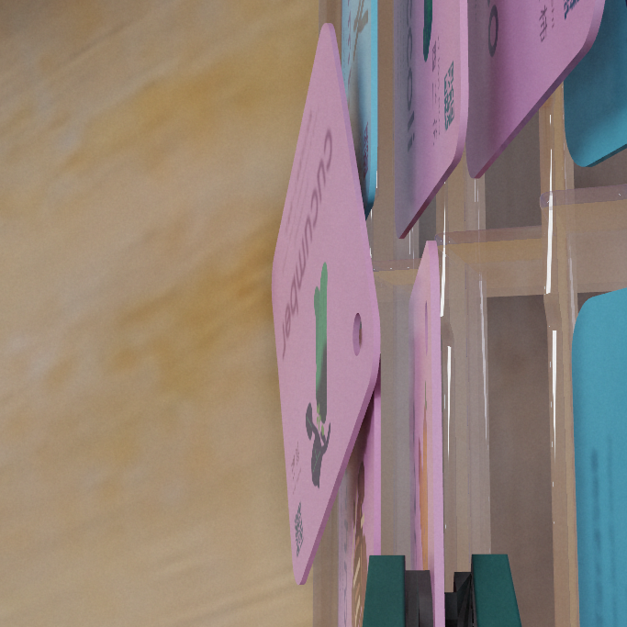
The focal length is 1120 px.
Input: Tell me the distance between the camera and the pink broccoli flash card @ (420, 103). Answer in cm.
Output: Looks like 18.0 centimeters.
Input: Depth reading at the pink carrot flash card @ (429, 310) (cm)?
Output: 12.5 centimeters, roughly.
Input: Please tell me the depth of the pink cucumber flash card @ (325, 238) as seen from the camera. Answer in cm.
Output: That's 20.1 centimeters.
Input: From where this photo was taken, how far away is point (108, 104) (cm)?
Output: Somewhere near 29.4 centimeters.
